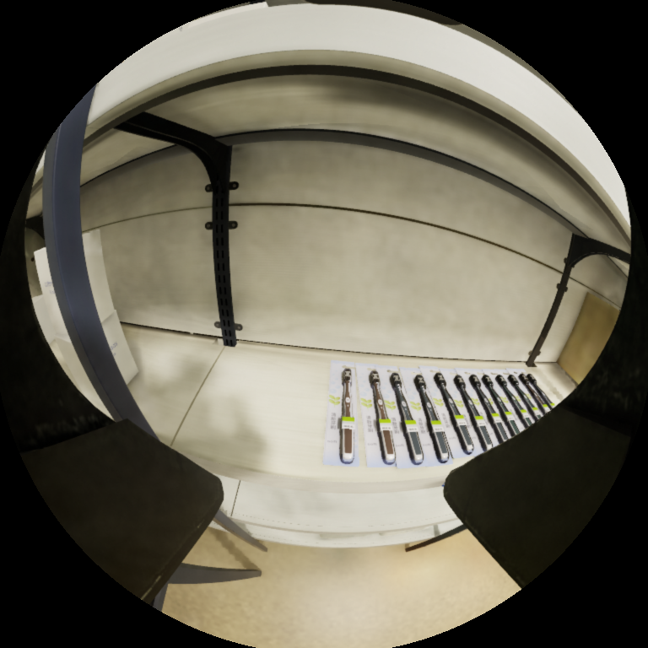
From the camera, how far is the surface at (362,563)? 826 millimeters
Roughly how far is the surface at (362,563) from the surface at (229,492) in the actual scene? 1126 millimeters
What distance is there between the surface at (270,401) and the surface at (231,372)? 107 millimeters
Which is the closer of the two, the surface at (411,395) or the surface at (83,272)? the surface at (83,272)
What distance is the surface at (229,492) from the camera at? 520 millimeters
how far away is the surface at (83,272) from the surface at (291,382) 360 millimeters
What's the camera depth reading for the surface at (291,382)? 405 millimeters
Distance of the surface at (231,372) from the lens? 409 millimeters
